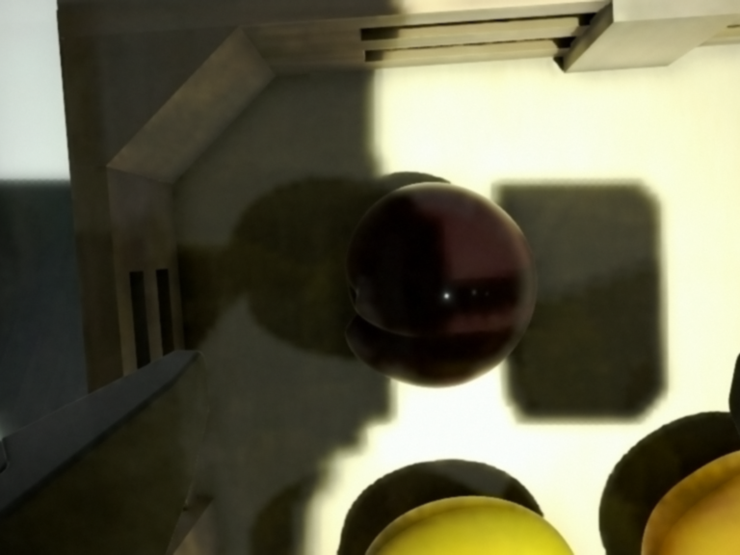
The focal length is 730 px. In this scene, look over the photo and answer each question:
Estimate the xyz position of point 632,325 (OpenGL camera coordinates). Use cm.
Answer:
(7.7, -1.4, -21.2)

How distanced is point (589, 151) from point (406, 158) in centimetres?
5.3

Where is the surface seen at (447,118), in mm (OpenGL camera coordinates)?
(23, 46, -211)

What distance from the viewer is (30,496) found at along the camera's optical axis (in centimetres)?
6.7

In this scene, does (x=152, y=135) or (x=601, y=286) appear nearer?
(x=152, y=135)

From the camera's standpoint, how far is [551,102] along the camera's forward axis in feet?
0.69

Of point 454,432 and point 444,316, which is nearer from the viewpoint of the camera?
point 444,316

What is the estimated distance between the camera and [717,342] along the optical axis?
0.21 metres

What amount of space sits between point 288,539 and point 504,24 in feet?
0.52

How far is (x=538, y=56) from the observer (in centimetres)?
20.8

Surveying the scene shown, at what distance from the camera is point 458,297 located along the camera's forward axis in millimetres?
162

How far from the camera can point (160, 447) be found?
0.09 m

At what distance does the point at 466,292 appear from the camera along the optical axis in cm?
16.2

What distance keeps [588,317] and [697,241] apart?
3.9 cm

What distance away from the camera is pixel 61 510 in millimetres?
72

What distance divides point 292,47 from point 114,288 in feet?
0.24

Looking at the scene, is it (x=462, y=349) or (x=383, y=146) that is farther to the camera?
(x=383, y=146)
